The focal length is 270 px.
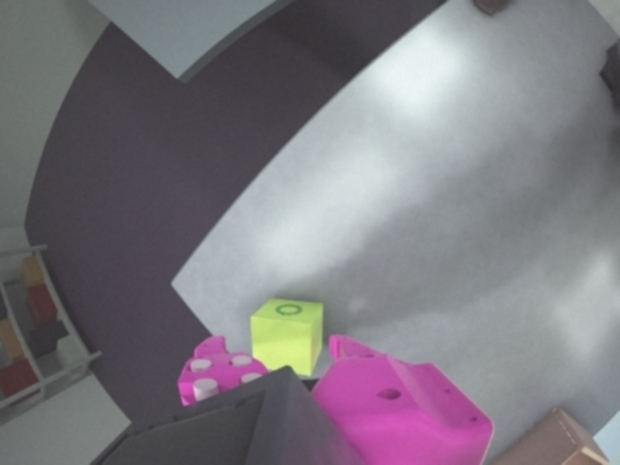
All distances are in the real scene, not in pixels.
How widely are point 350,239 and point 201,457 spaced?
12.9cm

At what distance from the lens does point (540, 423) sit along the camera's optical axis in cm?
11.3

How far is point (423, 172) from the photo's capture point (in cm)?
12.7

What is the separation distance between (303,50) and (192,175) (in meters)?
0.66

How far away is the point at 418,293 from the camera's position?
0.13m

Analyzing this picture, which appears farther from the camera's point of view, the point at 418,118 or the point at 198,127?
the point at 198,127

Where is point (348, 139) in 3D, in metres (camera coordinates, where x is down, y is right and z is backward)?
(-0.049, 0.020, -0.134)

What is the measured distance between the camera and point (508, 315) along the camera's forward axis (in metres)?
0.12

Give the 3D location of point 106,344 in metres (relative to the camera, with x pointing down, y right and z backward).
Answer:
(0.741, -1.350, -1.299)

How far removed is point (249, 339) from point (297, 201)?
93mm

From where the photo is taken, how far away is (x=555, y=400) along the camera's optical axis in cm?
11.3

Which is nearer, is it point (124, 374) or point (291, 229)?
point (291, 229)

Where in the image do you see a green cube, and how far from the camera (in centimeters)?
(299, 333), 11.8 centimeters

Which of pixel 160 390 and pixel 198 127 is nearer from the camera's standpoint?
pixel 198 127

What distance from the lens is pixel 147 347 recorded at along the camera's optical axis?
1180mm

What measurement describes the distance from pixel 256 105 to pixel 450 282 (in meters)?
0.97

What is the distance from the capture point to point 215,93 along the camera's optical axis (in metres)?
0.94

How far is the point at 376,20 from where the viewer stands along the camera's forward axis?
77.3cm
